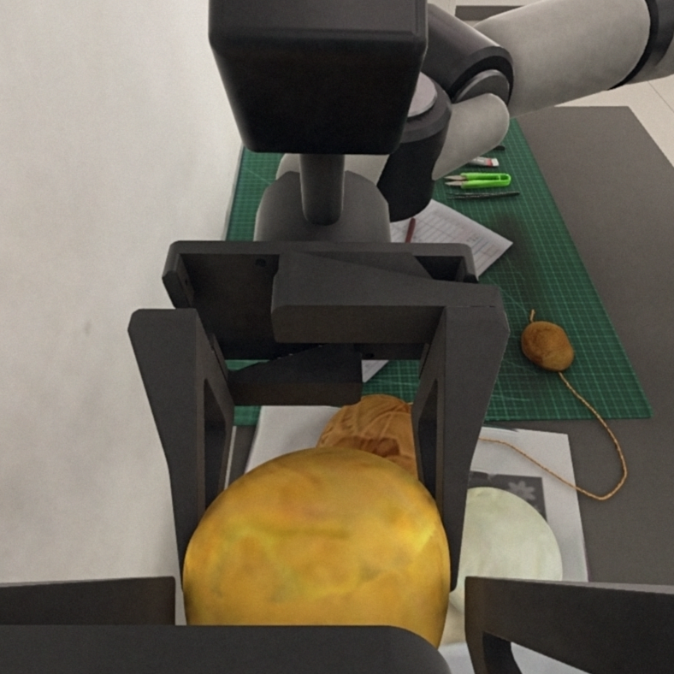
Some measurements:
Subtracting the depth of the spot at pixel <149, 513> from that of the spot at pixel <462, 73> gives -15.4 cm.
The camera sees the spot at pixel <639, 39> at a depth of 29.6 cm.
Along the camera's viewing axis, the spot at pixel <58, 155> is 27.8 cm out.
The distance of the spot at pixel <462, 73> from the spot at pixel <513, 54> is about 5.2 cm.
